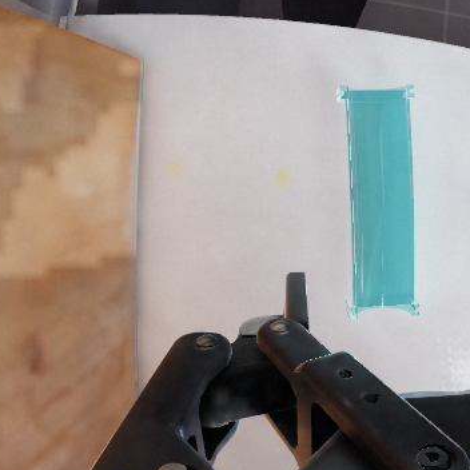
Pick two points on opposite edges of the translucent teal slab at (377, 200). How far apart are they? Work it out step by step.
True size ≈ 13.6 cm
Endpoints: (375, 89), (380, 308)
Size in the image = √((380 − 375)² + (308 − 89)²) = 219 px
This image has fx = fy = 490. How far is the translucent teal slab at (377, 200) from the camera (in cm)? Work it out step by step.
Distance from the camera = focal length × true size / size in the image = 490 × 13.6 / 219 = 30.4 cm
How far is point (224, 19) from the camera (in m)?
0.278
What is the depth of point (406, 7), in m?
0.991
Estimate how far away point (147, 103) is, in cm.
29.2
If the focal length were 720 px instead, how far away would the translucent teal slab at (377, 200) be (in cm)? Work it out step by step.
Distance from the camera = focal length × true size / size in the image = 720 × 13.6 / 219 = 44.7 cm
